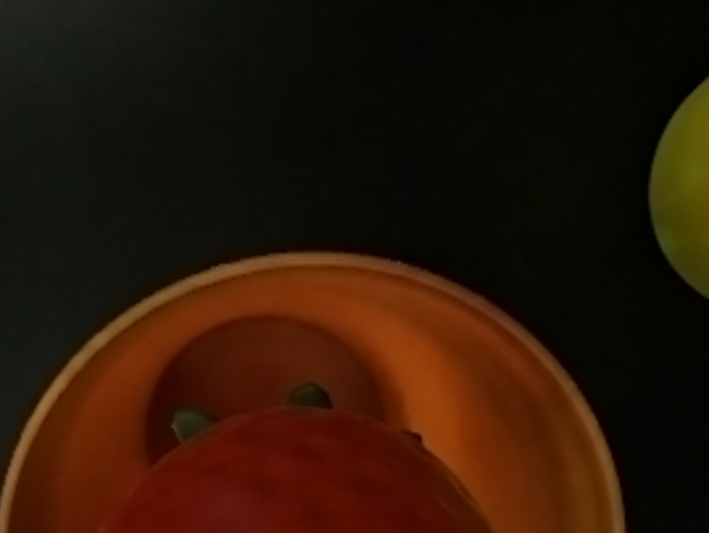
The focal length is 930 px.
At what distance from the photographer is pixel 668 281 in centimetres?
20.8

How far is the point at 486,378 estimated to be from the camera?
136 millimetres

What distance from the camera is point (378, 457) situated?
79 mm

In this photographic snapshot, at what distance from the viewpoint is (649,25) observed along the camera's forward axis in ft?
0.669

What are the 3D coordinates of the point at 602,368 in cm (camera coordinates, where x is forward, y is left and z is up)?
(20.7, -5.2, -2.3)

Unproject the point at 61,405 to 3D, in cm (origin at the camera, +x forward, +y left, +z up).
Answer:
(11.1, 3.7, -1.7)

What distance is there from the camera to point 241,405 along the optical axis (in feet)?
0.638

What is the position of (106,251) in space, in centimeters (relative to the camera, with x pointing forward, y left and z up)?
(19.2, 5.3, 0.3)

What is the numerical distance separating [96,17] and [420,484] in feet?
0.468

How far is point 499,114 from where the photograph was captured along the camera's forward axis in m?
0.201

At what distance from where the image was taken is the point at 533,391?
124 millimetres

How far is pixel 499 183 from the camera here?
202mm

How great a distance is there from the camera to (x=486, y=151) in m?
0.201
